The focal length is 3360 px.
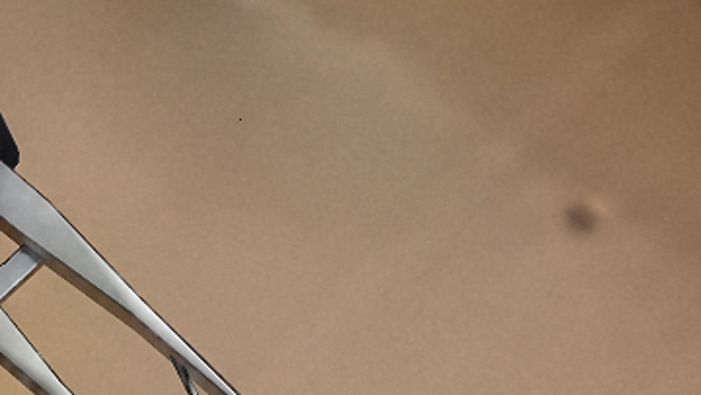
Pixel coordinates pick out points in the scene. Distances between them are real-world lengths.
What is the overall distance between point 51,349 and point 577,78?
0.083 meters

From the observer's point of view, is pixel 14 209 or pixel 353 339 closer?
pixel 14 209

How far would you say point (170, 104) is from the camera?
47.0 cm

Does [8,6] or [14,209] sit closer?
[14,209]

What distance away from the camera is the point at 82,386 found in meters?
0.457

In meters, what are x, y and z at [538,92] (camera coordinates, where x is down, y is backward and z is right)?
(-0.015, -0.472, 0.026)

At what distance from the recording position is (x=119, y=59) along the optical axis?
47.2 cm

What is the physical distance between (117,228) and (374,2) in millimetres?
49

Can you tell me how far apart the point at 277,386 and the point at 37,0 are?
2.59 inches

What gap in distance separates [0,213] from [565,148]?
0.113 m

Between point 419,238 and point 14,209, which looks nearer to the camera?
point 14,209

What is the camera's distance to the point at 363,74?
47.2cm

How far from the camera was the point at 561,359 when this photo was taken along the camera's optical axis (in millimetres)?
460

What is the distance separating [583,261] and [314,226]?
0.037 m

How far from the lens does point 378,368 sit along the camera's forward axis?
45.9 cm

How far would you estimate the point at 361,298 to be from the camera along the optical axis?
46.2cm

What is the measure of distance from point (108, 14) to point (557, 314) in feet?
0.251

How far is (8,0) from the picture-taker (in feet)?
1.556

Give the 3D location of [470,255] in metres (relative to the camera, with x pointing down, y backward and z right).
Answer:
(0.008, -0.464, 0.017)

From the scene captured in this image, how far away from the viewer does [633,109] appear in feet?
1.547

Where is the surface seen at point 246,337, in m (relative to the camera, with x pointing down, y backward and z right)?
(0.019, -0.460, -0.014)
